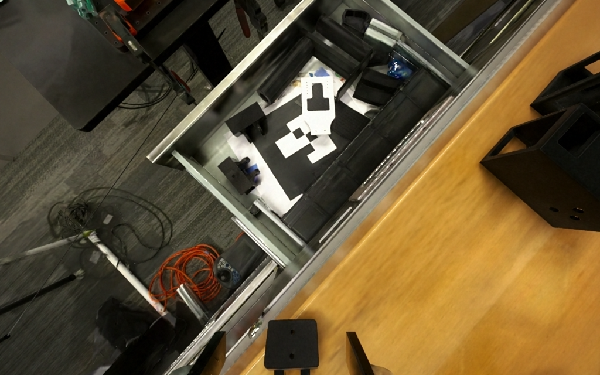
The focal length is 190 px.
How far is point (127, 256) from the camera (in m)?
1.10
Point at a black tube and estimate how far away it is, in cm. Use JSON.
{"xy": [286, 72], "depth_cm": 39.5}
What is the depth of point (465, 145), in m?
0.17
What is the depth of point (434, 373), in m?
0.16
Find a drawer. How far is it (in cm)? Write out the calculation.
Position in the image: (341, 214)
Edge pixels: (266, 300), (512, 24)
Size in pixels = √((512 - 266)² + (300 - 24)²) = 370 px
Real size ≈ 57.2 cm
Depth = focal length · real size / size in pixels = 190 · 57.2 / 370 = 29.4 cm
